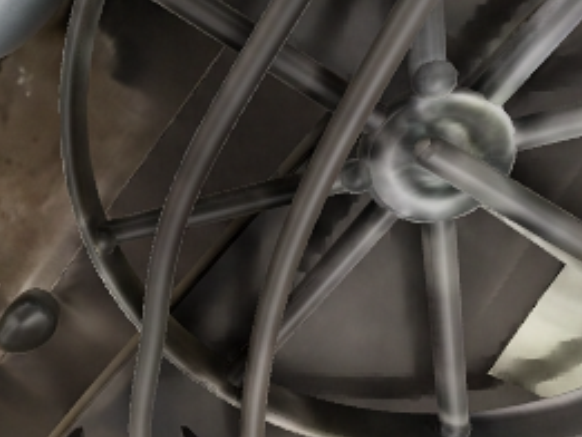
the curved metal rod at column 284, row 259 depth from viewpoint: 0.11 m
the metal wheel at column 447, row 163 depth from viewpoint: 0.11 m
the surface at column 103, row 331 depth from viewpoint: 0.88 m
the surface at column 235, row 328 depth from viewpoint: 0.14 m
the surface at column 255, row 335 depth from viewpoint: 0.12 m
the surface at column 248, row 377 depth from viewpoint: 0.13 m
